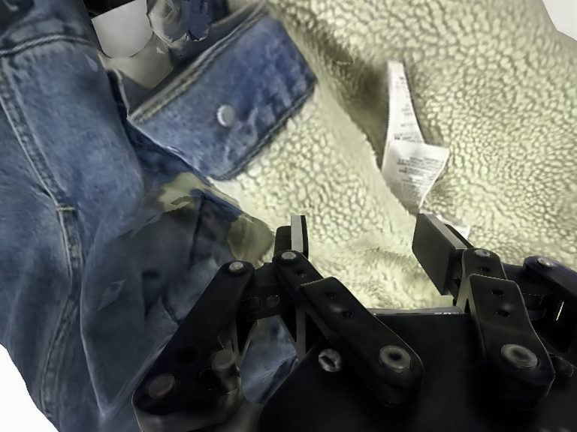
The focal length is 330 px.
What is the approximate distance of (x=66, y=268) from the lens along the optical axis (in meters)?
0.243

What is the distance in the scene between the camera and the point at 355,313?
8.3cm

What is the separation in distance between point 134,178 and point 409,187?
18.2cm

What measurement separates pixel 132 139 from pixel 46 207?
105 mm

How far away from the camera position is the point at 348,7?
174mm

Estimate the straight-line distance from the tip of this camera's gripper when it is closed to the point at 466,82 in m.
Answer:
0.103

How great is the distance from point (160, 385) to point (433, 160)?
186mm

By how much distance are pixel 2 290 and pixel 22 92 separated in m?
0.150

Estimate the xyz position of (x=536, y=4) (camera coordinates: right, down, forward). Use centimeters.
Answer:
(12.6, -10.7, 16.7)

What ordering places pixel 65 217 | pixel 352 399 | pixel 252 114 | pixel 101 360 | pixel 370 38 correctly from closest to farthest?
pixel 352 399
pixel 252 114
pixel 370 38
pixel 101 360
pixel 65 217

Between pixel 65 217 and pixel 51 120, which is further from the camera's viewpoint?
pixel 65 217

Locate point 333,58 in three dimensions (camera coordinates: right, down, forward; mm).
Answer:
(26, -92, 194)

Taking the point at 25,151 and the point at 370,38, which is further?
the point at 25,151

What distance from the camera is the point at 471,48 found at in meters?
0.171

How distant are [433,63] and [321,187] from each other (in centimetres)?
9.2

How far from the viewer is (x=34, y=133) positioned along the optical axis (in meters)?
0.203

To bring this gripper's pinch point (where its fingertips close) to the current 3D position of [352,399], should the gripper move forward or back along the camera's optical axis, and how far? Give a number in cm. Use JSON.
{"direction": "back", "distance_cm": 9.9}

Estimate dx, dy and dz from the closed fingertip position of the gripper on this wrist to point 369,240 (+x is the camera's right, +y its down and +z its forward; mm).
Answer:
(16, 9, 39)

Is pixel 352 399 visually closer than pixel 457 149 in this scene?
Yes

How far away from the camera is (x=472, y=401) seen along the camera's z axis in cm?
6.9

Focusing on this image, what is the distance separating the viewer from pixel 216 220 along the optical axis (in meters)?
0.278

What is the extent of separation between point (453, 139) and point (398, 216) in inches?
2.27

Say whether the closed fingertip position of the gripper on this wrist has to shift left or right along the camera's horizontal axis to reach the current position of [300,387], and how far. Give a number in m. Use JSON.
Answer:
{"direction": "left", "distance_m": 0.032}

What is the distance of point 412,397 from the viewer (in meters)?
0.064

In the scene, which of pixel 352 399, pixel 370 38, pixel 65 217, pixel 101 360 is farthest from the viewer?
pixel 65 217

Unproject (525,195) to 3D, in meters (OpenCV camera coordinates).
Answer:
(0.157, -0.014, 0.219)

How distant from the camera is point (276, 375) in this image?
11.95 inches
